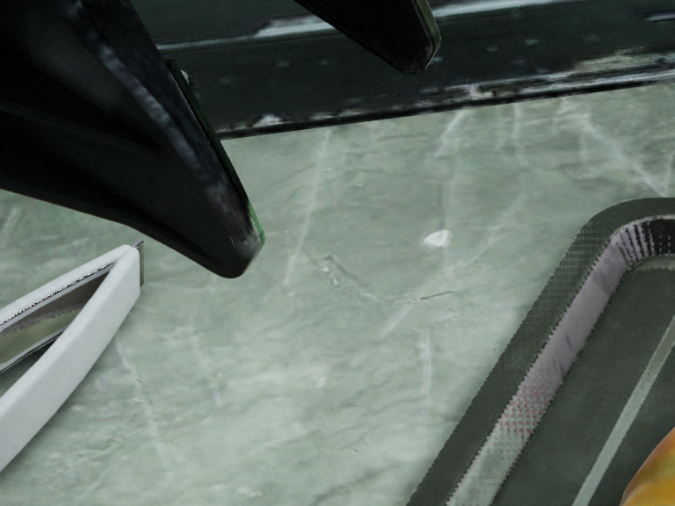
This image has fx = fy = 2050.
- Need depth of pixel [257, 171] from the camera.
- 742 millimetres
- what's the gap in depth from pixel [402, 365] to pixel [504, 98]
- 115 millimetres
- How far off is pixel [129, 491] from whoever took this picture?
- 616 millimetres
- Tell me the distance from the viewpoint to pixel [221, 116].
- 764 millimetres
